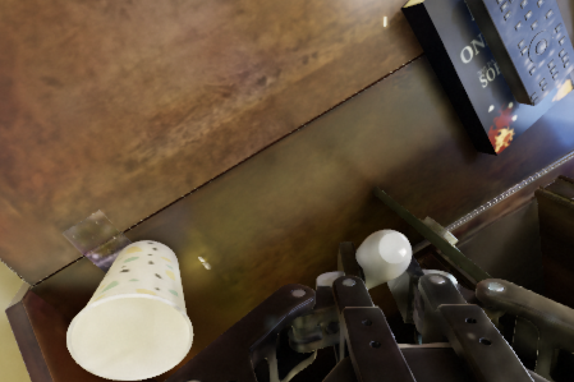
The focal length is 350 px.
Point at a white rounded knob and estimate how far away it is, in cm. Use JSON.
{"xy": [390, 253], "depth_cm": 12.2}
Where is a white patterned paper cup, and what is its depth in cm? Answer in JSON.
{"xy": [155, 331], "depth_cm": 33.1}
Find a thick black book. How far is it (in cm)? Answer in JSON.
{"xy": [481, 92], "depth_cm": 35.6}
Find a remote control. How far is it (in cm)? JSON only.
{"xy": [526, 18], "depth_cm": 30.6}
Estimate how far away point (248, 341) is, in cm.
9.5
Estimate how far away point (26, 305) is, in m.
0.329
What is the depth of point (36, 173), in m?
0.308
